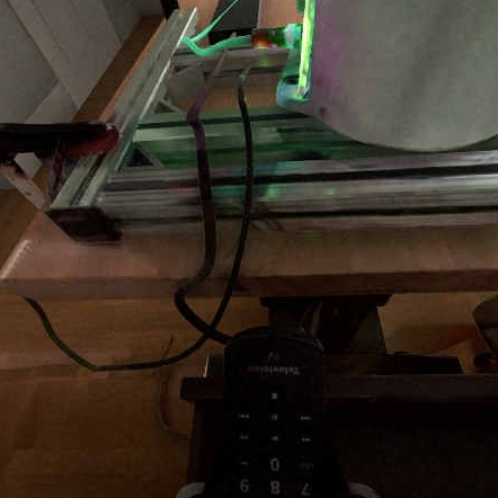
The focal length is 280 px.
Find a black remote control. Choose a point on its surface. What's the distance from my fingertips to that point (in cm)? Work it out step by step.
Where the fingertips would meet: at (272, 454), depth ~ 15.2 cm
Black remote control: at (273, 391), depth ~ 13.3 cm
Forward = object depth - fingertip depth = 13.3 - 15.2 = -1.9 cm
Right of the fingertips ~ -0.1 cm
Down from the fingertips ~ -4.5 cm
Distance = sqrt(forward**2 + right**2 + down**2) = sqrt((-1.9)**2 + (-0.1)**2 + (-4.5)**2) = 4.9 cm
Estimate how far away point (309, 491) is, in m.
0.131
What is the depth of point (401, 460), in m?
0.260
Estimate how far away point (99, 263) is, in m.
0.214
